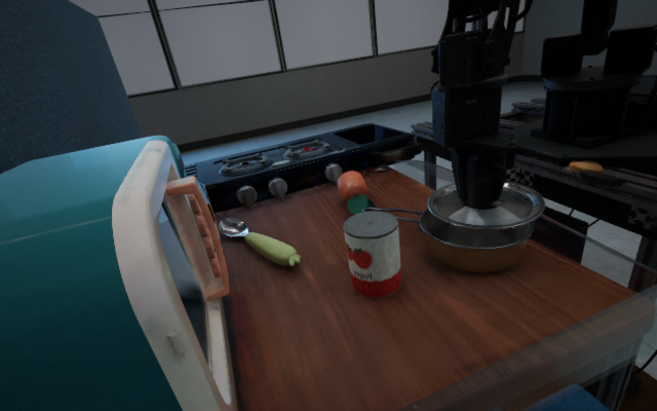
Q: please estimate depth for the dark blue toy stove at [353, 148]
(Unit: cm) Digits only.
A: 55.4
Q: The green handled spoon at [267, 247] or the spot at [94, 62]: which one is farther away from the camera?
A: spot at [94, 62]
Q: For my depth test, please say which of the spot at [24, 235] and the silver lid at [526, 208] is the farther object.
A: silver lid at [526, 208]
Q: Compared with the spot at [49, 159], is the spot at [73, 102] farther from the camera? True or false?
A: true
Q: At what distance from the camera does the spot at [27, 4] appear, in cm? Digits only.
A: 33.7
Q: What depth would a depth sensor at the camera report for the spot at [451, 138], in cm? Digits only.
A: 26.6
